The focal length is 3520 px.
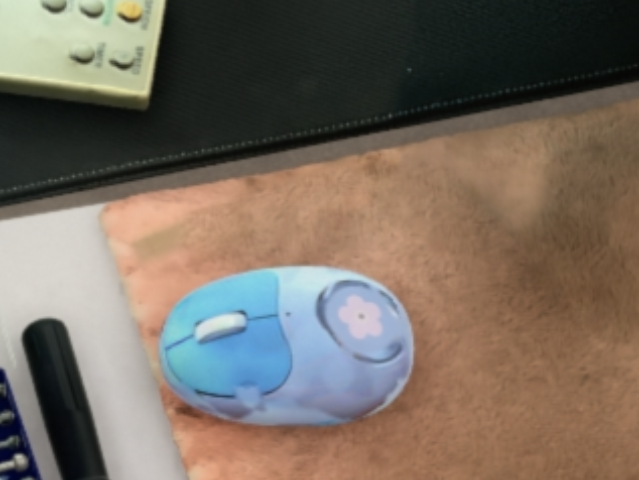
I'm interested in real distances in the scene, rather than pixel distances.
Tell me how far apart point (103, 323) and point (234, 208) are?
0.069 metres

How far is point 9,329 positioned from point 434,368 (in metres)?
0.158

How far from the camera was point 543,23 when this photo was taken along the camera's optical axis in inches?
54.72

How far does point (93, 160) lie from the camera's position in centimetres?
134.0

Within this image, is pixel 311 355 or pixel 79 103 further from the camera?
pixel 79 103

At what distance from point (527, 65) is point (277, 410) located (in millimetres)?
195

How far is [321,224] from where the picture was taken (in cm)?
132.9

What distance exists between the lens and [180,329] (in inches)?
50.23

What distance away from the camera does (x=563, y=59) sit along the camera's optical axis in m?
1.382

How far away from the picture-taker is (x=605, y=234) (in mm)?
1336

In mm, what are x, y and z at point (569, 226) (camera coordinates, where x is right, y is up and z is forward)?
(95, 5, 1336)

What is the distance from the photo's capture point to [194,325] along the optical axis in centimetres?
127.4

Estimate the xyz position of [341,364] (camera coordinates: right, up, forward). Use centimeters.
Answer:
(0.8, -4.5, 126.7)

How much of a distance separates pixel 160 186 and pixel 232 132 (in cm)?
3.7

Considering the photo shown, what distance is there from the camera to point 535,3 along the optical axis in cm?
139.5
